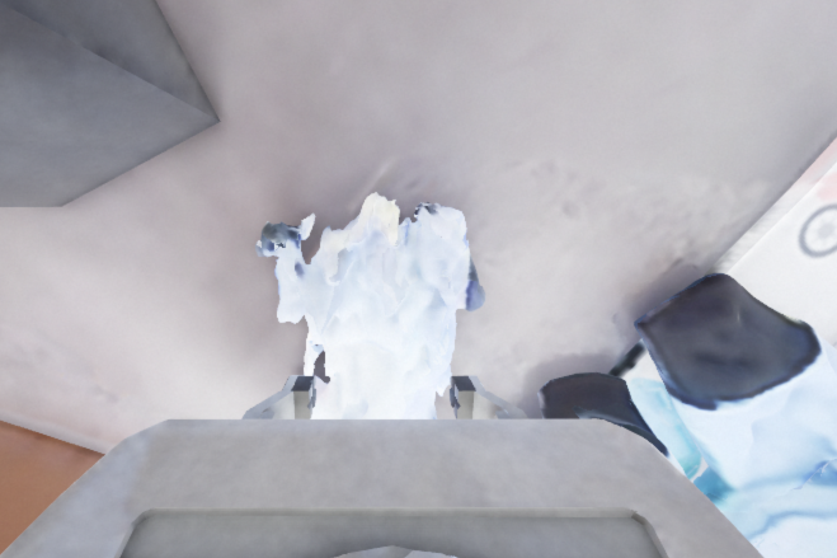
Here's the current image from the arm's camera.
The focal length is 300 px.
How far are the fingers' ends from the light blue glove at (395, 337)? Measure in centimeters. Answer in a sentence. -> The straight-line distance between the gripper tips and the light blue glove at (395, 337) is 2.9 centimeters.
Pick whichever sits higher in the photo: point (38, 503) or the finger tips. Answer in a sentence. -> In the photo, the finger tips appear higher than point (38, 503).
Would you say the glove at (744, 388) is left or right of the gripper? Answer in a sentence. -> The side of the gripper that the glove at (744, 388) is on is the right.
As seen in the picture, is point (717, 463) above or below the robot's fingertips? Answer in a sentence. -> Point (717, 463) appears below the robot's fingertips in the picture.
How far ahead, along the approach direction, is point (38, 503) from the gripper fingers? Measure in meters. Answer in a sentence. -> Depth-wise, along the approach, point (38, 503) lies in front of the fingers by 0.019 meters.
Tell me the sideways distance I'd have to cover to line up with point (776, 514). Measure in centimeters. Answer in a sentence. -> Centering the tool tip on point (776, 514) calls for a sideways translation of 27.1 centimeters to the right.
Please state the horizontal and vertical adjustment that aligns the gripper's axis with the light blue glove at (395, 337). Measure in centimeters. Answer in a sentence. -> The in-plane displacement from the gripper axis to the light blue glove at (395, 337) amounts to 0.8 centimeters to the right and 2.2 centimeters up.
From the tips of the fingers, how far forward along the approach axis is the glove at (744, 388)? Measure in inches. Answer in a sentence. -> The axial distance from the jaws to the glove at (744, 388) is 0.5 inches.
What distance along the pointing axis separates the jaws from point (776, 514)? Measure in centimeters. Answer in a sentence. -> In the gripper's forward direction, the gap from the tips to point (776, 514) measures 1.1 centimeters.
